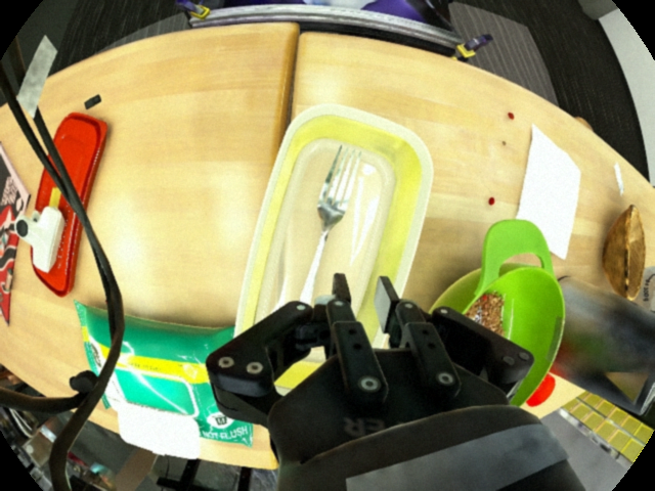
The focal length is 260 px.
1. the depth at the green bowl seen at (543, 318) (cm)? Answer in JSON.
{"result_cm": 21.9}
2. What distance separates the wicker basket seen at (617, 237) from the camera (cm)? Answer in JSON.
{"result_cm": 24.9}
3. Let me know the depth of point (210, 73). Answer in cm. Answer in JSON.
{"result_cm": 21.5}
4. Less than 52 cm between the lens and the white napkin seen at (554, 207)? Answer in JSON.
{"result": true}
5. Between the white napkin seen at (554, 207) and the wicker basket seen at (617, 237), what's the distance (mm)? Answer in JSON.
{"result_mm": 193}
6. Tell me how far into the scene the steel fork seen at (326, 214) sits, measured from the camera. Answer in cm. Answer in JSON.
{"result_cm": 23.8}
